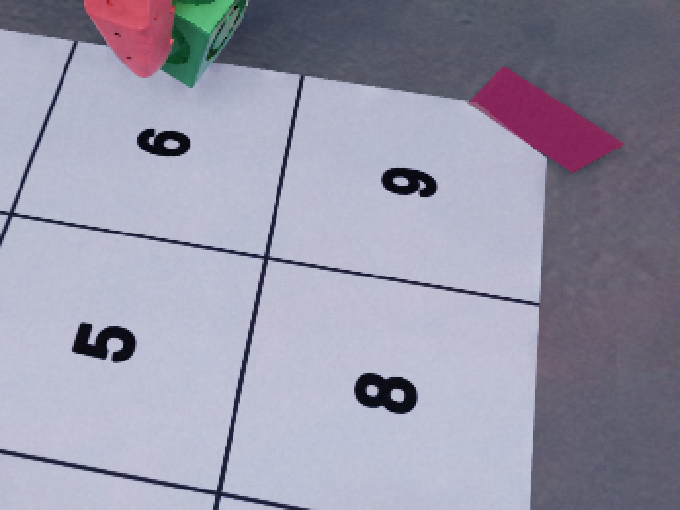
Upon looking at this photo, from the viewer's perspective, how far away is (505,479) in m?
0.26

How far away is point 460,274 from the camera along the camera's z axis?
0.963ft

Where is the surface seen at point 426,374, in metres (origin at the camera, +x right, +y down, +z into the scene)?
(0.017, 0.024, 0.276)

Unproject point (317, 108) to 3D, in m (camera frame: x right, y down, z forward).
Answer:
(-0.006, -0.036, 0.322)

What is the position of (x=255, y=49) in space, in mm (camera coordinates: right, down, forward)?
(-22, -53, 334)

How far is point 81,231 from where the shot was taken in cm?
28.8

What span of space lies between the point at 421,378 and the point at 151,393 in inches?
2.19

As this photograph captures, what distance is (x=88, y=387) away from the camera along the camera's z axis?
0.26 meters

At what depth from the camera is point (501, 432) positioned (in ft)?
0.88

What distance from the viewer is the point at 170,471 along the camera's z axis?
254 millimetres

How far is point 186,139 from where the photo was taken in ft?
1.02

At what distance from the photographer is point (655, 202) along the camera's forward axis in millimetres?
315

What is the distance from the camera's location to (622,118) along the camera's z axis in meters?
0.33
